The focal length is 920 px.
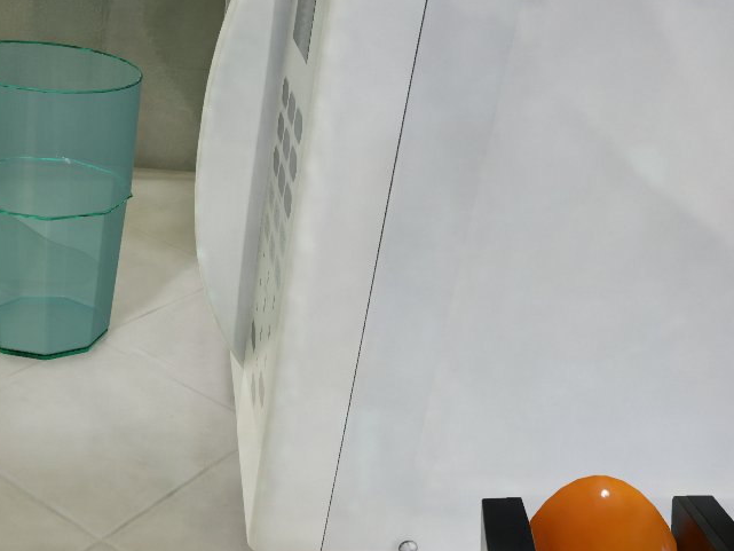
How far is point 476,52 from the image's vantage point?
0.26 m

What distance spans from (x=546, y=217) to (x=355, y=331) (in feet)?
0.23

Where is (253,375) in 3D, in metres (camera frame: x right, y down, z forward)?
(-0.043, 0.038, 0.347)

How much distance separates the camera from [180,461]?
0.41m

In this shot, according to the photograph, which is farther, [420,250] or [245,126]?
[245,126]

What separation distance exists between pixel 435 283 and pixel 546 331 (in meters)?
0.04

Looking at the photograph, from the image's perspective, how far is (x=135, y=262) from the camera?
0.58 metres

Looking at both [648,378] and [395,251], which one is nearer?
[395,251]

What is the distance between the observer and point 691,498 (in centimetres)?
15.7

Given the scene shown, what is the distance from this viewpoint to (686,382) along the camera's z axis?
328mm

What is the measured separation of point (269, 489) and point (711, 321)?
0.538ft

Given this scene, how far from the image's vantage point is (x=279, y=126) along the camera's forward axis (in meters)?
0.33

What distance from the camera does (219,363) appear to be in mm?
486

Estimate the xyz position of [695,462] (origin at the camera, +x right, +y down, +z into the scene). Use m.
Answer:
(0.124, 0.071, 0.346)

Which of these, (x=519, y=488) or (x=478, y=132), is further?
(x=519, y=488)

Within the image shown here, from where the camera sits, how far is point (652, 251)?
30.1 centimetres

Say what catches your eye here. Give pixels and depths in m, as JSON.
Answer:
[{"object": "teal plastic cup", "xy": [34, 289], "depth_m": 0.439}]

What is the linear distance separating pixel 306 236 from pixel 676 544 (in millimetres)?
151
